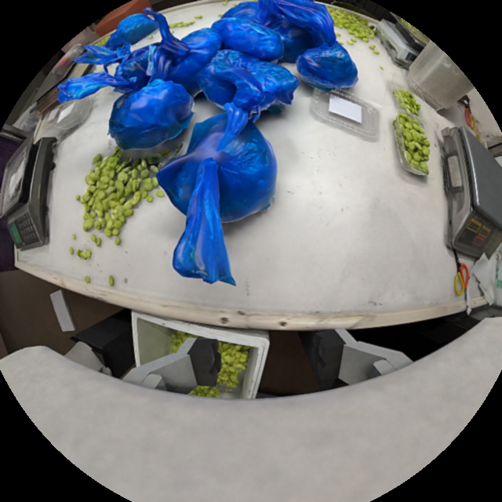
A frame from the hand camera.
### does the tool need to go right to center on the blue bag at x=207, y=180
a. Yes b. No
b

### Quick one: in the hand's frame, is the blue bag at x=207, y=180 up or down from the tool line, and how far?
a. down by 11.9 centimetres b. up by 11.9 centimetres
b

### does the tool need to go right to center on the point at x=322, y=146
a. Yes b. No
a

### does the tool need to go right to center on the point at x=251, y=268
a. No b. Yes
a

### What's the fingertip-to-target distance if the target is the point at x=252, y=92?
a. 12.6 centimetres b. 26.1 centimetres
b

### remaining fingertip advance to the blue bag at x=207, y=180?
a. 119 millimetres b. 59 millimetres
a

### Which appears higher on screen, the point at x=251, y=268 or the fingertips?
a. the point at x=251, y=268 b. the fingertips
a

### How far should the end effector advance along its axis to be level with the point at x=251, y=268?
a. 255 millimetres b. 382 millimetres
a

